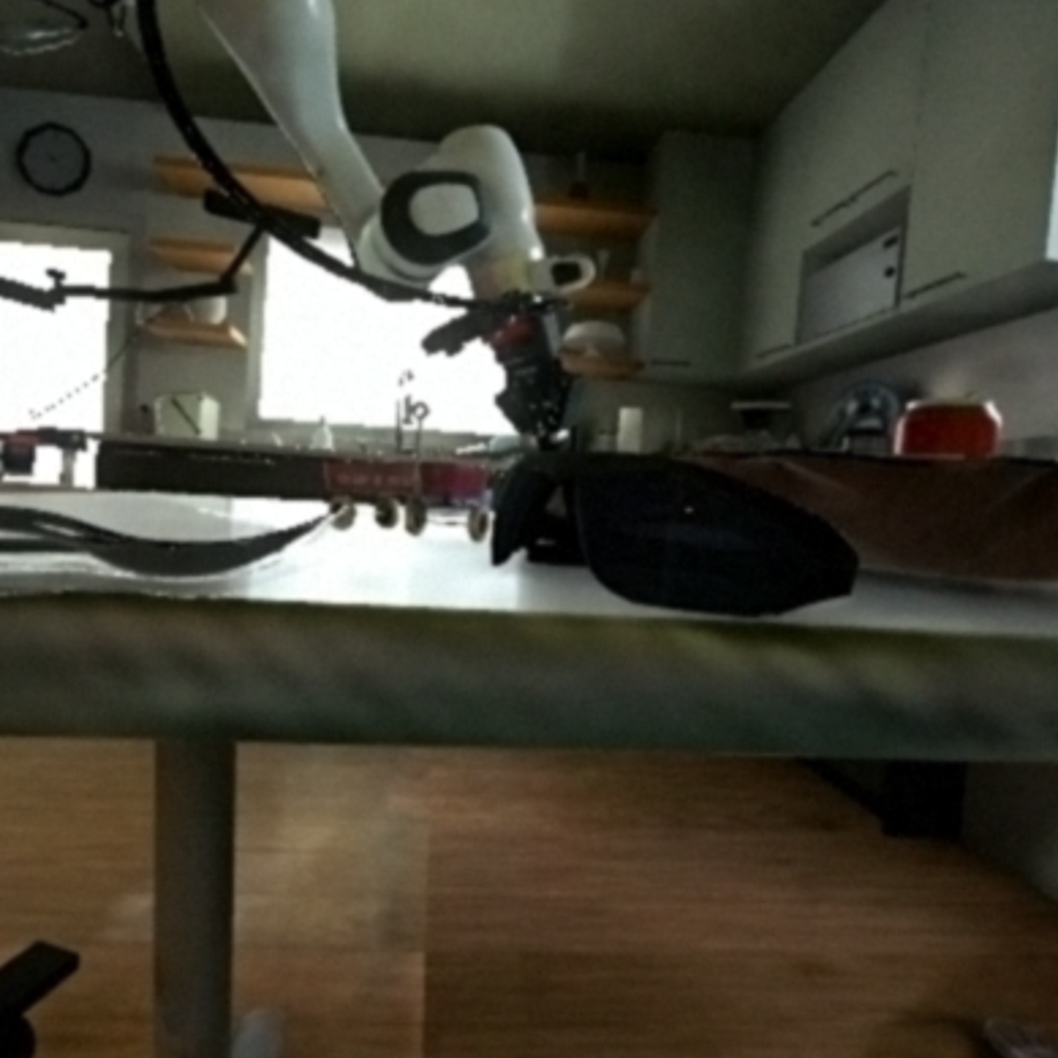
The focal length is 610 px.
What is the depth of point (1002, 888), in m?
1.291
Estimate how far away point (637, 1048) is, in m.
0.858
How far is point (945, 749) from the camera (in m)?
0.161
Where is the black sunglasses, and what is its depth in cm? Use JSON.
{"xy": [645, 531], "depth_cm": 16.7}
